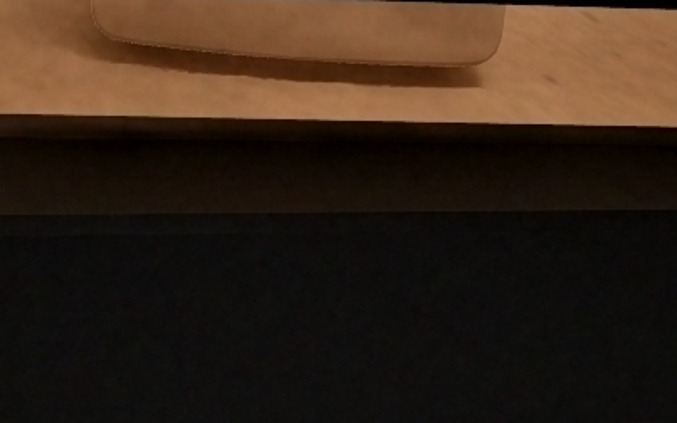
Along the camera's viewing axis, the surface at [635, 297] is 19 inches out.
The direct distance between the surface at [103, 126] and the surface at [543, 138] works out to 6 inches.
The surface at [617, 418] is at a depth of 20 inches.
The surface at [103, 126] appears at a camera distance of 16 inches.
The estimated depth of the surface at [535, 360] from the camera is 19 inches.
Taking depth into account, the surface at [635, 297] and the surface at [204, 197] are 7 inches apart.
